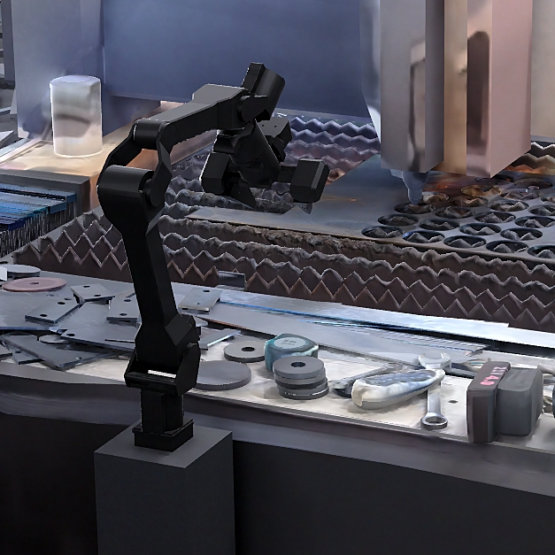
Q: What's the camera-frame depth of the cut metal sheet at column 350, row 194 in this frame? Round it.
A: Around 4.4 m.
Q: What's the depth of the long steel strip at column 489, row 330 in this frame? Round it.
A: Around 3.6 m.
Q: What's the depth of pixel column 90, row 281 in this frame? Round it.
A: Around 4.0 m.
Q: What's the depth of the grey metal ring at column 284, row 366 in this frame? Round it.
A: Around 3.4 m.
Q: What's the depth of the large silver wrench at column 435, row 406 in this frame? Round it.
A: Around 3.3 m.
